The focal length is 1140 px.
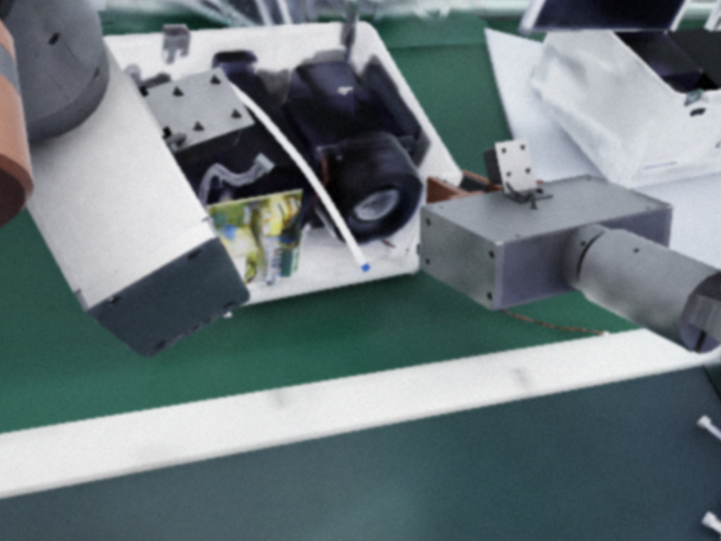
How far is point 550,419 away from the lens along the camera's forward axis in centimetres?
83.4

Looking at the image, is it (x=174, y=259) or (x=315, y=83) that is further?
(x=315, y=83)

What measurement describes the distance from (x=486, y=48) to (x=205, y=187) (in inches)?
20.49

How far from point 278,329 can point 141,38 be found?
0.761 feet

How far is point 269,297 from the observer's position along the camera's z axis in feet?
2.732

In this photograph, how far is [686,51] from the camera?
3.492 feet

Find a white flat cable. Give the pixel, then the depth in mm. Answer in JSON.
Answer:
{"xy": [330, 204], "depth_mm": 801}

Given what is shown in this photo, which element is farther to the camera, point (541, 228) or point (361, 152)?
point (361, 152)

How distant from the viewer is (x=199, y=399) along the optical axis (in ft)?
2.517

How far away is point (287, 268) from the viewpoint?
819 millimetres

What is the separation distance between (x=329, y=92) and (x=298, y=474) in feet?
0.998

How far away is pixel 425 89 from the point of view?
1.088 meters

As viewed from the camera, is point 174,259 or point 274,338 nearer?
point 174,259

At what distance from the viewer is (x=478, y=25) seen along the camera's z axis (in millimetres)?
1185

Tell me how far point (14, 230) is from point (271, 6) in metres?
0.359

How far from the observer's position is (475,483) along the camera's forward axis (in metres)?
0.776

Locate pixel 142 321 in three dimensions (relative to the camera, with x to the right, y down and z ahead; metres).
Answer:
(-0.069, 0.016, 0.362)

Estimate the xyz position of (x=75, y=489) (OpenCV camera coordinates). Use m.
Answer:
(-0.173, 0.133, 0.698)
